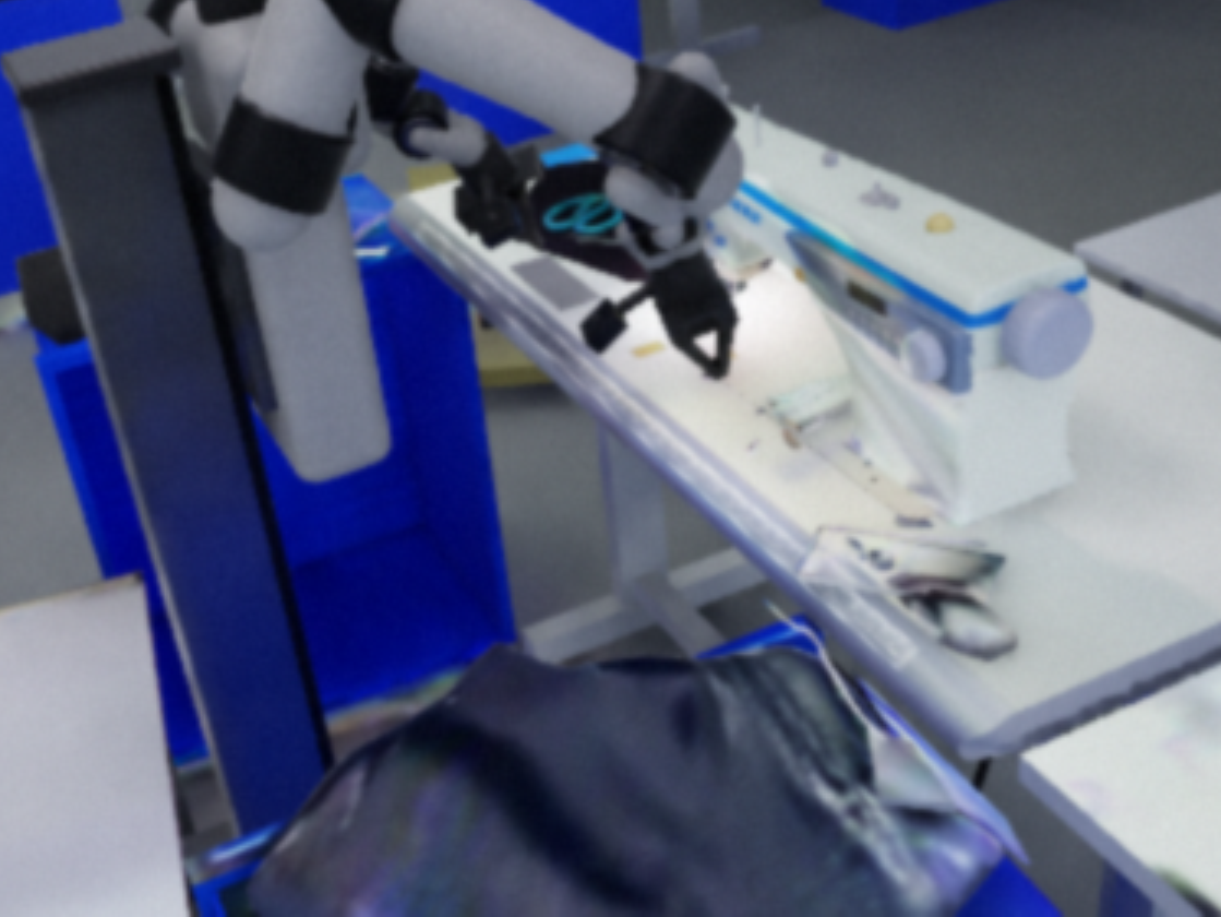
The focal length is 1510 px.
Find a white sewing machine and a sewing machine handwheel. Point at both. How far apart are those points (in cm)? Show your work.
White sewing machine: pixel (983, 417), depth: about 123.7 cm
Sewing machine handwheel: pixel (1026, 342), depth: about 116.9 cm
Difference in the image plane: about 6.0 cm
Depth difference = 123.7 - 116.9 = 6.8 cm
Total distance = sqrt(difference in the image plane^2 + depth difference^2) = sqrt(6.0^2 + 6.8^2) = 9.1 cm
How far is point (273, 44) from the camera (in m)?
1.083
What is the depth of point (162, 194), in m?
1.218
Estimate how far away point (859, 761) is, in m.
1.090
